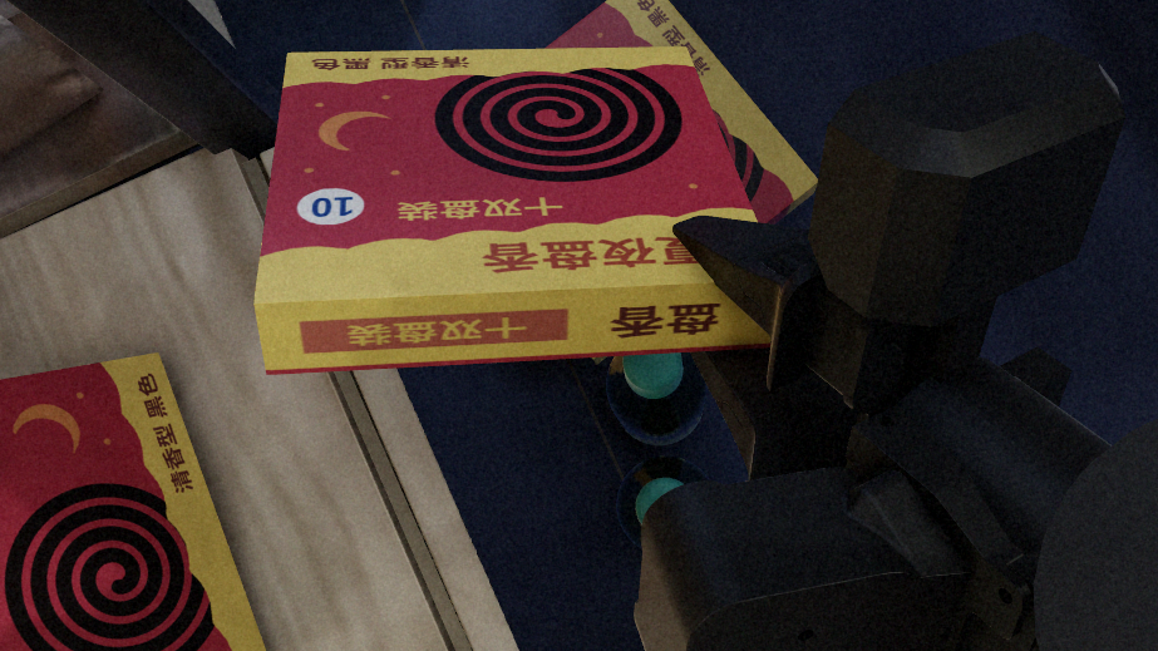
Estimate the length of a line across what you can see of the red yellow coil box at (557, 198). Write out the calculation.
Actual size: about 13.0 cm
Opposite edges: (264, 214), (743, 188)
Size in pixels = sqrt((743 - 264)^2 + (214 - 188)^2) = 480 px
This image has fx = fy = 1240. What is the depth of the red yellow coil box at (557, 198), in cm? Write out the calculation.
Depth = focal length * actual size / size in pixels = 1240 * 13.0 / 480 = 33.6 cm
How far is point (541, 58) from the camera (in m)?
0.404
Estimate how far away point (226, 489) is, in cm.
50.2
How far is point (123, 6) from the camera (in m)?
0.386
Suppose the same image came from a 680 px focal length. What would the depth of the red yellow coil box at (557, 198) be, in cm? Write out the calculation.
Depth = focal length * actual size / size in pixels = 680 * 13.0 / 480 = 18.4 cm
